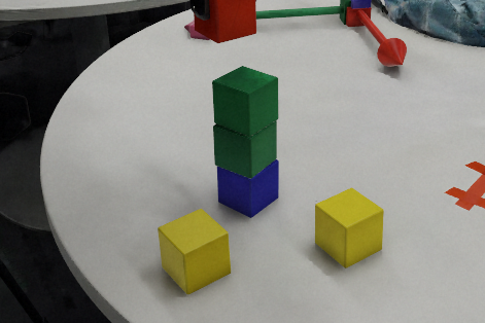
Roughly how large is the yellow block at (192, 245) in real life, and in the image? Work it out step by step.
Actual size ≈ 6.8 cm
Opposite edges: (179, 218), (211, 282)
Apparent size = √((211 − 179)² + (282 − 218)²) = 72 px
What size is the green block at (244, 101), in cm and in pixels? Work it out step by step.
Actual size ≈ 6.7 cm
Opposite edges: (213, 102), (277, 100)
Apparent size = √((277 − 213)² + (102 − 100)²) = 64 px
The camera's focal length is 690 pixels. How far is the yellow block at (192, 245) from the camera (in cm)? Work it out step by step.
Depth = focal length × actual size ÷ apparent size = 690 × 6.8 ÷ 72 = 65.2 cm
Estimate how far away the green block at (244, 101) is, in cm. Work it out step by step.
Depth = focal length × actual size ÷ apparent size = 690 × 6.7 ÷ 64 = 72.2 cm
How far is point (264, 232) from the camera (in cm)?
72.2
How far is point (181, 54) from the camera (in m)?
1.15
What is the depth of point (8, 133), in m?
2.26
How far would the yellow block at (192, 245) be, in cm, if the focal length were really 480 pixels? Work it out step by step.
Depth = focal length × actual size ÷ apparent size = 480 × 6.8 ÷ 72 = 45.3 cm
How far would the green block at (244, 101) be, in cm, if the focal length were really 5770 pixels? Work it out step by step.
Depth = focal length × actual size ÷ apparent size = 5770 × 6.7 ÷ 64 = 604.0 cm
